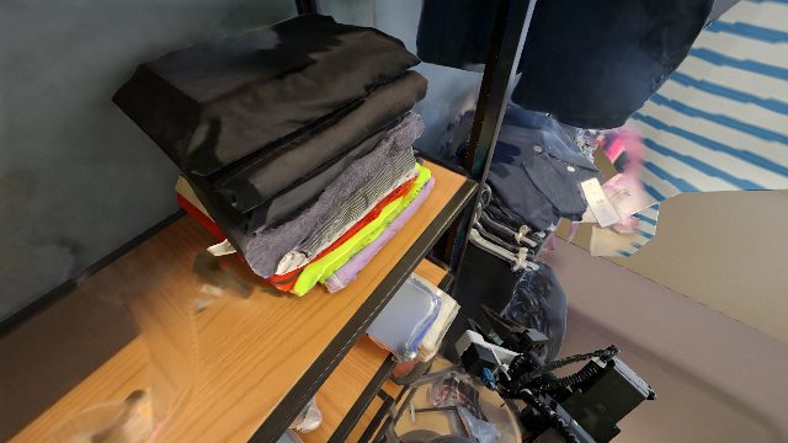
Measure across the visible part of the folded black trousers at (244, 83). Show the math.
Physical size: about 25.8 cm
Opposite edges: (145, 134), (359, 25)
Size in pixels = sqrt((359 - 145)^2 + (134 - 25)^2) = 240 px
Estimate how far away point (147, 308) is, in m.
0.340
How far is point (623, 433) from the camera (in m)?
1.219
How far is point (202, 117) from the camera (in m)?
0.221
